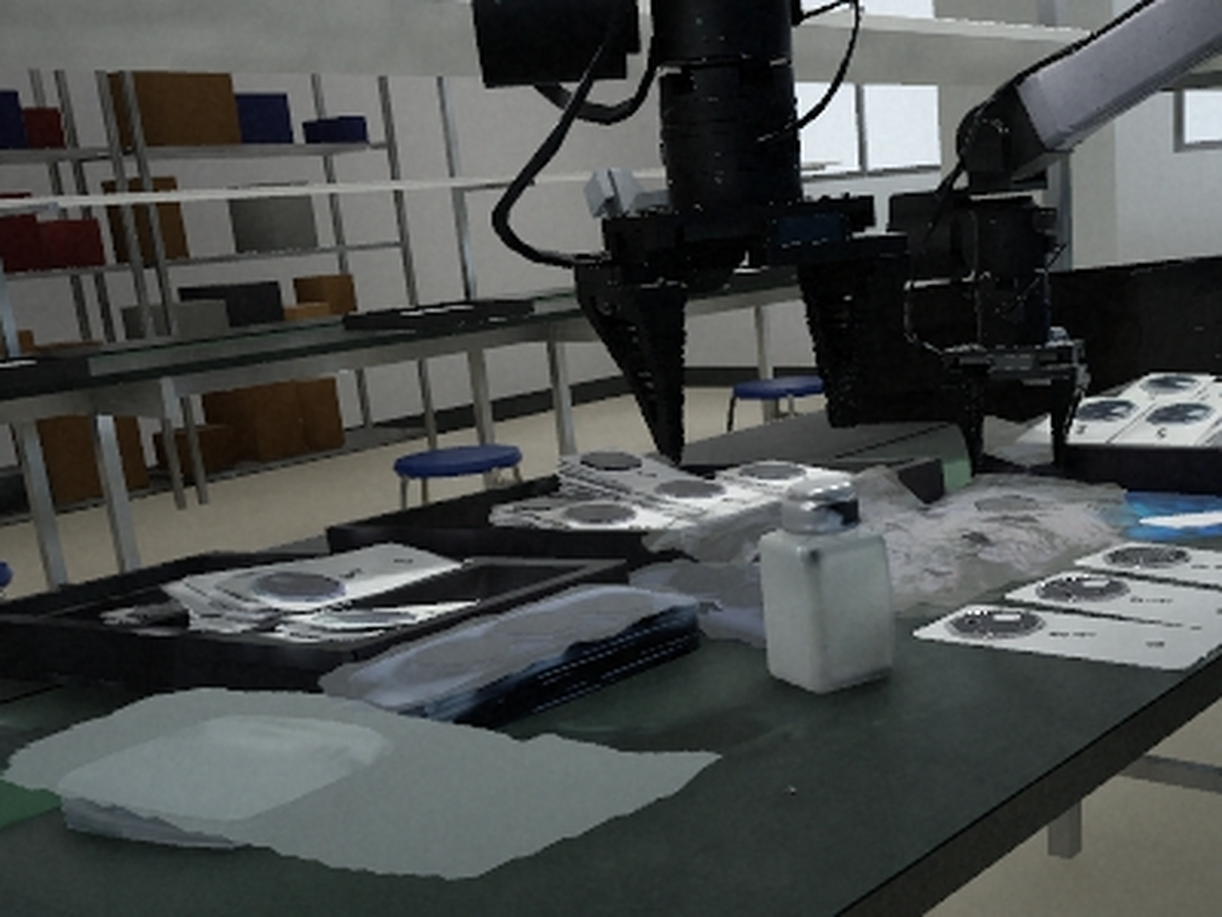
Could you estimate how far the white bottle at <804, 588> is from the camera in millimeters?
794 mm.
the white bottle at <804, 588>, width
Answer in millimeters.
69 mm.
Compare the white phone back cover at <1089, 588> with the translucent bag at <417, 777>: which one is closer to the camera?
The translucent bag.
